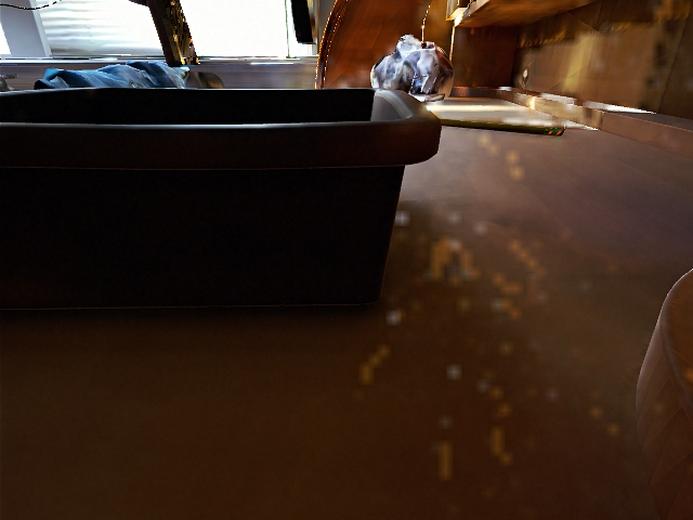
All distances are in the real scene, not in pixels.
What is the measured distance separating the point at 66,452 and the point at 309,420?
43 mm

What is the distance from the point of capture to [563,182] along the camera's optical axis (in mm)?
231

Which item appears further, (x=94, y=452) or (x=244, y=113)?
(x=244, y=113)

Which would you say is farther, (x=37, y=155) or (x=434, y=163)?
(x=434, y=163)

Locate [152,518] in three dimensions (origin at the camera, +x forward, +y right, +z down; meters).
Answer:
(0.060, -0.029, 0.039)

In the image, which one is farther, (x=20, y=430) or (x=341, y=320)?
(x=341, y=320)

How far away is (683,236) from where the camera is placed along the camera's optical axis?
0.157m

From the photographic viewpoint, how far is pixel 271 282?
10.4 centimetres

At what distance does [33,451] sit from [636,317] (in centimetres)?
14.0

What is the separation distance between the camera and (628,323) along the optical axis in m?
0.104

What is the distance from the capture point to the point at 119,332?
10.2cm

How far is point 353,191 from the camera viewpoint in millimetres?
88

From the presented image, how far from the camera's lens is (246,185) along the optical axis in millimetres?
87

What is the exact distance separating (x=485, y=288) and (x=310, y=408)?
0.225ft

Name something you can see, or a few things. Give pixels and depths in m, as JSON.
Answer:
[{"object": "black tray", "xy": [74, 193], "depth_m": 0.088}, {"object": "yellow pencil", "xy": [517, 129], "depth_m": 0.405}]

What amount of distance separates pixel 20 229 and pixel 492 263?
0.441 ft

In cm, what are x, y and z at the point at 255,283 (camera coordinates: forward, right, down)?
(10.4, -2.4, 0.6)

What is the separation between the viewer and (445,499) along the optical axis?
0.203 feet
